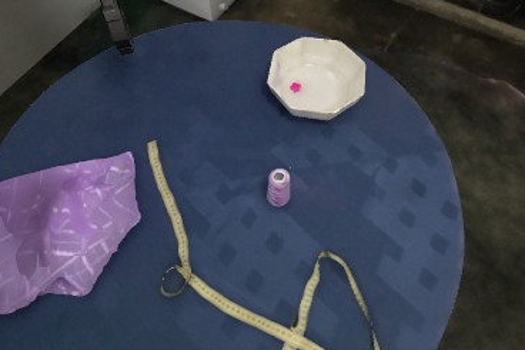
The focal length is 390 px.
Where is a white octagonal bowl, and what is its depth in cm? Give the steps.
Pixel: (301, 60)
Edges: (269, 72), (364, 84)
Apparent size = sqrt((364 - 269)**2 + (84 - 72)**2) = 96 px
Physical size ~ 22.8 cm
Distance from the camera = focal length * physical size / apparent size = 390 * 22.8 / 96 = 92.6 cm
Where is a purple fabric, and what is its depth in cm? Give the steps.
Pixel: (7, 233)
Edges: (40, 171), (69, 294)
Apparent size = sqrt((69 - 40)**2 + (294 - 171)**2) = 126 px
Physical size ~ 24.9 cm
Distance from the camera = focal length * physical size / apparent size = 390 * 24.9 / 126 = 77.1 cm
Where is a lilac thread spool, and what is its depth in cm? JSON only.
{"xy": [280, 185], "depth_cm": 73.9}
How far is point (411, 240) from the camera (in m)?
0.81
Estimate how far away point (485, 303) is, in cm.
146.4
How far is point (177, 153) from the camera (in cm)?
86.6
